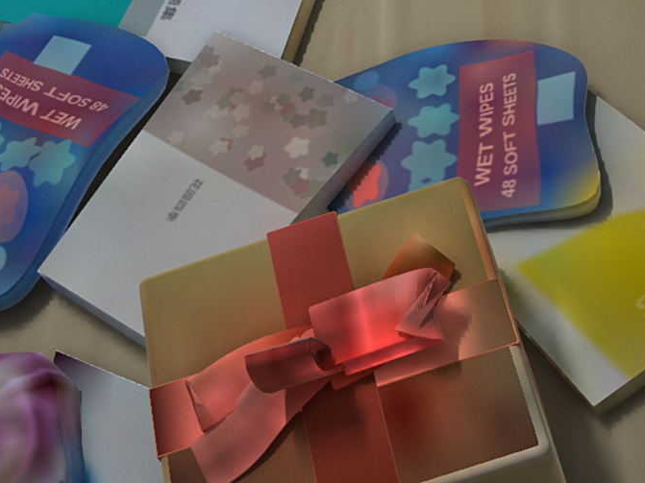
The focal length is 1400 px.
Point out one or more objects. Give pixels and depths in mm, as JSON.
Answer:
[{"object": "gift box", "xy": [400, 381], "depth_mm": 734}]

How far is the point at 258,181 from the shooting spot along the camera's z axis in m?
0.94

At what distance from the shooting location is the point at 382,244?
0.78 metres

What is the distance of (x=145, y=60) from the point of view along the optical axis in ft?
3.40

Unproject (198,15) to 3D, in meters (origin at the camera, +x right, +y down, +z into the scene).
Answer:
(-0.093, -0.170, 1.054)

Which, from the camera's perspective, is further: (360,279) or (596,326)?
(596,326)

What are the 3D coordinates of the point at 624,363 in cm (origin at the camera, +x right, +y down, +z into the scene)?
(17.8, 7.2, 81.6)

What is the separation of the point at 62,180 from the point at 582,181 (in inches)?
14.36

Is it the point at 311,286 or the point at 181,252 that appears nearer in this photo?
the point at 311,286

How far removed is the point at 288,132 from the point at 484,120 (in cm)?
13.5

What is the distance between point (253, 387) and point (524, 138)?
0.27 metres

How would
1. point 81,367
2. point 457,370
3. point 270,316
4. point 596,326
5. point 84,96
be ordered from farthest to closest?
1. point 84,96
2. point 81,367
3. point 596,326
4. point 270,316
5. point 457,370

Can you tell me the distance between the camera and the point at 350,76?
1003mm

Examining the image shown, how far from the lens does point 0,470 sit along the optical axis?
846mm

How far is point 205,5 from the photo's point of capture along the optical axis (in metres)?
1.06

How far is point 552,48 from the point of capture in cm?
93.7

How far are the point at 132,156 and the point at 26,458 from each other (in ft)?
0.78

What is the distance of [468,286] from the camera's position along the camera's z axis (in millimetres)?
752
